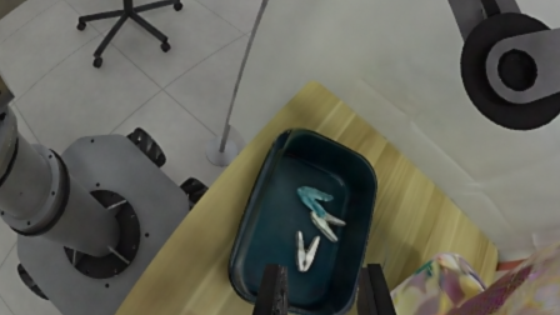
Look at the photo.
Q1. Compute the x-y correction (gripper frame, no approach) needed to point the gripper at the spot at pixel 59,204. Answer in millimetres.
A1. left: 385 millimetres / down: 41 millimetres

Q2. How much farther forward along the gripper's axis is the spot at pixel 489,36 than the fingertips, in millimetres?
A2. 23 millimetres

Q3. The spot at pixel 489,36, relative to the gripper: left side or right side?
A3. right

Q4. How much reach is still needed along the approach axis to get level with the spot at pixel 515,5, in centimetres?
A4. 6.3 centimetres

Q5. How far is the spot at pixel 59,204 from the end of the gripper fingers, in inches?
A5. 16.5 inches

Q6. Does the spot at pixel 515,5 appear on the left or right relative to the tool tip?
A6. right

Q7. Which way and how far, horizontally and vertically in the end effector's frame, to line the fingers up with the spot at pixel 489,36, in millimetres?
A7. right: 80 millimetres / up: 124 millimetres

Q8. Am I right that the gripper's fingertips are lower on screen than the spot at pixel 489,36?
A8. yes

